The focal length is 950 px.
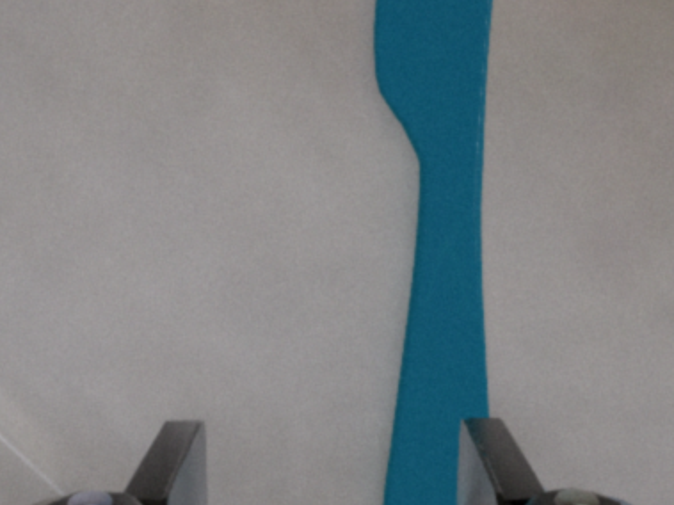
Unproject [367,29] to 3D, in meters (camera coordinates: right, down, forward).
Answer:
(0.006, -0.045, 0.194)

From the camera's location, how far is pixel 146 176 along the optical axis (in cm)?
20.2

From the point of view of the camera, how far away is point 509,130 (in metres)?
0.195

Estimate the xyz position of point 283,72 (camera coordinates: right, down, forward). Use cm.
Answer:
(-1.1, -3.7, 19.7)

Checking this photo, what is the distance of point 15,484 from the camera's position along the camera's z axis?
0.675ft

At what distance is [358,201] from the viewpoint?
200 millimetres

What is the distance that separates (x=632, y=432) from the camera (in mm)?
204

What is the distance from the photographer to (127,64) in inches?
7.82

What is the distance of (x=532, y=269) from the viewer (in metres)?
0.200

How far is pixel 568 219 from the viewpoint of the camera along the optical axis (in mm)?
198

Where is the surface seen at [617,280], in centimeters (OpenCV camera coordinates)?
(5.9, 0.6, 19.9)

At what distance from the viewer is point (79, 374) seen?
0.211 m
